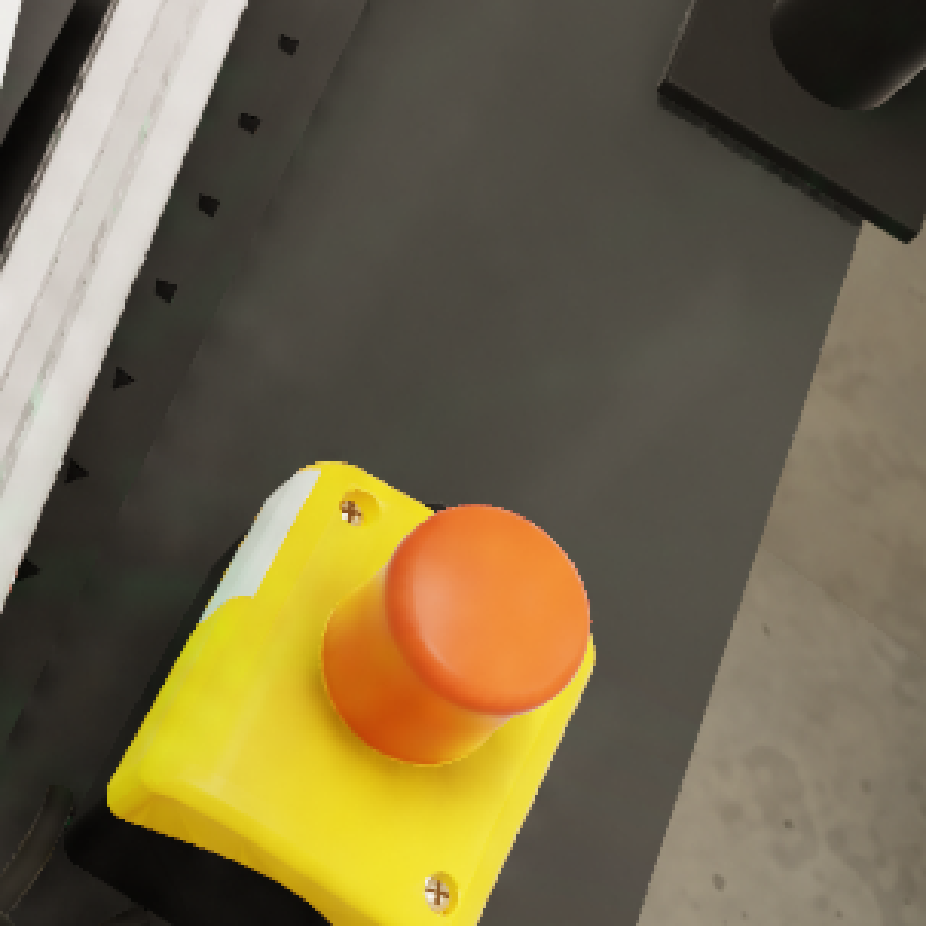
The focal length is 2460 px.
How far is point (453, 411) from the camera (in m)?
0.556
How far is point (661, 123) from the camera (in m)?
0.608
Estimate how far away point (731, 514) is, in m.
0.574
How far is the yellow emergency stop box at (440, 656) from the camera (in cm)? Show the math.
True size ≈ 5.0 cm
Endpoints: (358, 739), (555, 541)
Size in the image = sqrt((555 - 358)^2 + (739 - 541)^2) = 279 px
Depth = focal length * true size / size in the image = 2460 * 5.0 / 279 = 44.1 cm
